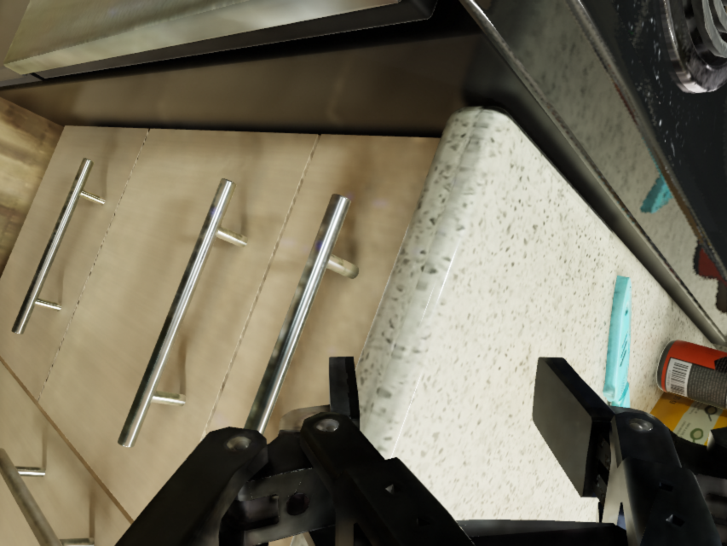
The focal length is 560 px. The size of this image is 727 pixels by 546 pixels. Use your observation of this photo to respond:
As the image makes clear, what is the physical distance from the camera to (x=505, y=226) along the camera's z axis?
29.2 cm

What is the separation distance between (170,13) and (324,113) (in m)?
0.11

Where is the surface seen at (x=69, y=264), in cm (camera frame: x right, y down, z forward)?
(-33.9, -0.9, 63.9)

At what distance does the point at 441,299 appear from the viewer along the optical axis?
0.27 metres

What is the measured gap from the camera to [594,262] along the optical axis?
0.38 meters

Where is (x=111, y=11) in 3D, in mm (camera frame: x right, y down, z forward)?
(-185, -191, 406)

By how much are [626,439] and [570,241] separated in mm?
251

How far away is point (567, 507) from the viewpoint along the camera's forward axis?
17.18 inches

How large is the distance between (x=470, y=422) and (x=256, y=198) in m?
0.24

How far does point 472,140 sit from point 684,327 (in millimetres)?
417

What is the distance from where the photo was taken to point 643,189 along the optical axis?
1.041ft

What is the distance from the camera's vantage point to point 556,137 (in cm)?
29.5

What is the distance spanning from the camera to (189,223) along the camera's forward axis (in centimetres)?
49.1

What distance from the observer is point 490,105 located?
0.29 m

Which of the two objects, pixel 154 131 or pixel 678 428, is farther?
pixel 154 131

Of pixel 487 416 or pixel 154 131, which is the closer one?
pixel 487 416

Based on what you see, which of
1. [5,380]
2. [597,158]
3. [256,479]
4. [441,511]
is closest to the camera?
[441,511]
